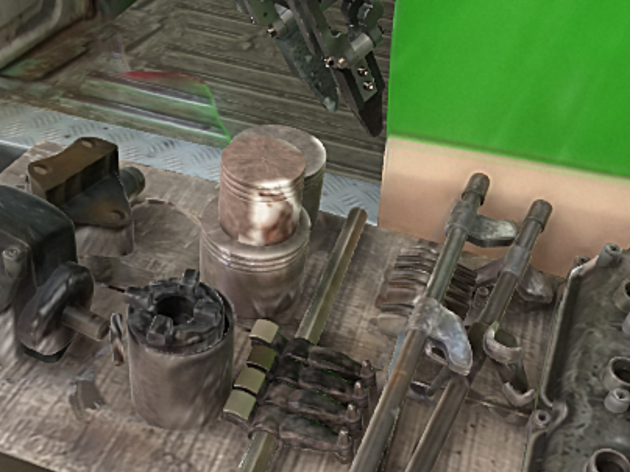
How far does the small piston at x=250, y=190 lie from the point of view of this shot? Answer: ~497 mm
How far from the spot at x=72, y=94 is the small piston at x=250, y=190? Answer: ~605 mm
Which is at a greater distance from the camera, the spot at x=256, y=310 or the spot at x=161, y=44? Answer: the spot at x=161, y=44
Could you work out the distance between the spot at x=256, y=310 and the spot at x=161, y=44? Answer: ~704 mm
